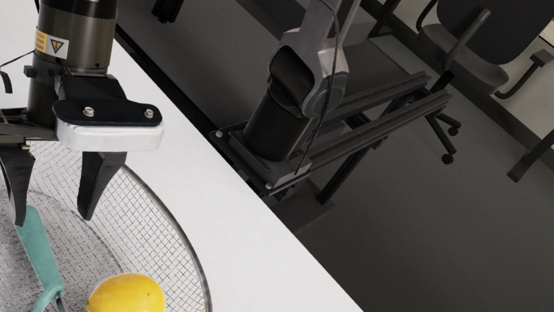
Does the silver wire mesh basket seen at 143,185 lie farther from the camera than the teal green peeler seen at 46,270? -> yep
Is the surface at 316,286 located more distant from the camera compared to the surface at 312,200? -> nope
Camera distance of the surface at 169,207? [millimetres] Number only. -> 651
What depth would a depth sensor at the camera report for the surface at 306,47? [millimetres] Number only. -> 660
